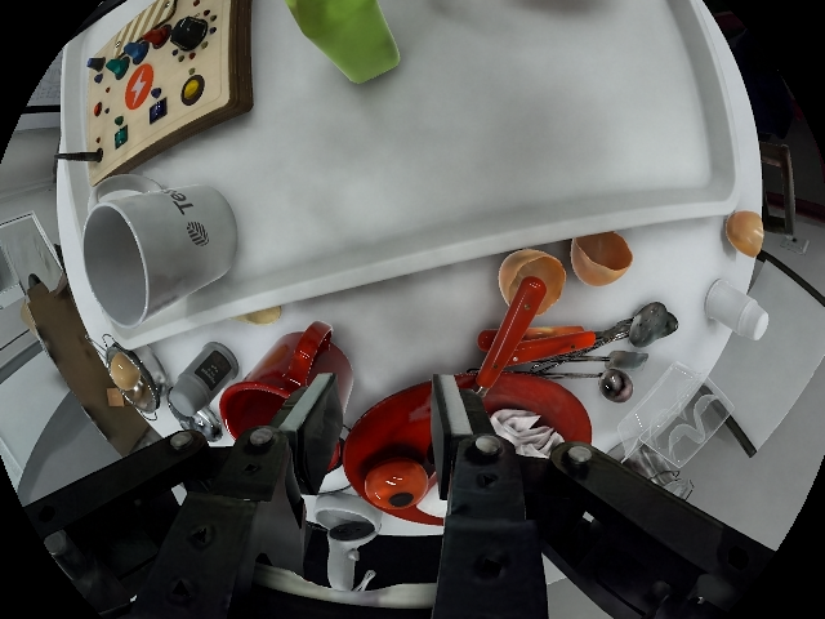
**Question:** Give me the fingertip distance to the red-handled knife at 524,303. (Unit: cm) Roughly is fine. Use a full sentence.
**Answer:** Right now, the red-handled knife at 524,303 is 11 cm from the gripper tips.

**Question:** Where is the grey tapered container at 188,392 vertically relative to where my hand is pointing, in the wrist camera image in cm? Roughly is fine. Use a full sentence.
**Answer:** According to the wrist camera, the grey tapered container at 188,392 sits relative to the claw's center line at 6 cm down.

**Question:** how far forward must the claw go to be level with the grey tapered container at 188,392
(Unit: cm) Roughly is fine. Use a full sentence.
**Answer:** The along-axis distance from the fingertips to the grey tapered container at 188,392 works out to 8 cm.

**Question:** remaining fingertip advance to the utensil at 529,335 in cm? Roughly is fine. Use a full sentence.
**Answer:** The axial distance from the jaws to the utensil at 529,335 is 12 cm.

**Question:** I need to know which of the white mug at 156,248 and the wooden busy board at 209,85 is closer to the gripper fingertips. Use a full sentence.
**Answer:** The jaws are nearer to one of the white mug at 156,248 and the wooden busy board at 209,85, namely the white mug.

**Question:** Estimate the left/right move needed to align the gripper with the white vr controller at 339,542. (Unit: cm) Roughly is fine. Use a full sentence.
**Answer:** The off-center distance of the white vr controller at 339,542 from the gripper centerline is 8 cm to the left.

**Question:** How far ahead of the fingertips, along the approach axis, is pixel 359,307 in cm? Roughly is fine. Use a full sentence.
**Answer:** For the fingertips to be even with pixel 359,307, the arm must advance 13 cm.

**Question:** What's the fingertip-to-target distance if the target is the round orange ornament at 396,489 in cm? Roughly is fine. Use a full sentence.
**Answer:** The distance from the fingertips to the round orange ornament at 396,489 is 20 cm.

